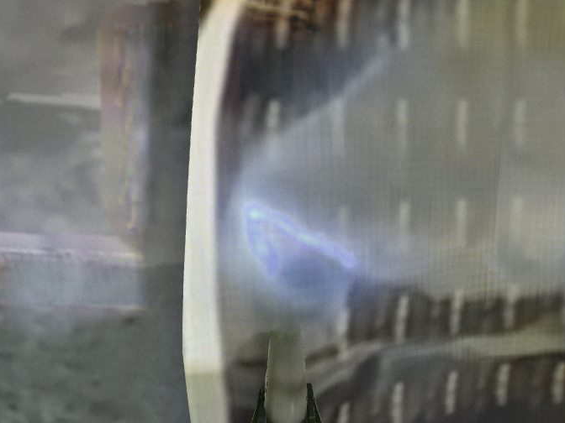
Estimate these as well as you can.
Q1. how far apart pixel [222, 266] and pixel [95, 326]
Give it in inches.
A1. 3 in.

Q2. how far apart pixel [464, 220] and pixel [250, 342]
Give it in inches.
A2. 3 in.

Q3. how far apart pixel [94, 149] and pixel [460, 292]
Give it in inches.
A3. 5 in.

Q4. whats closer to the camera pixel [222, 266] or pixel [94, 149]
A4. Pixel [222, 266].

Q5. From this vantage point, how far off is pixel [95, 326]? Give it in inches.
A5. 6 in.

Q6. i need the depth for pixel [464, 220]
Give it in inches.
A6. 5 in.

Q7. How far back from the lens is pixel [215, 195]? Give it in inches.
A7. 4 in.

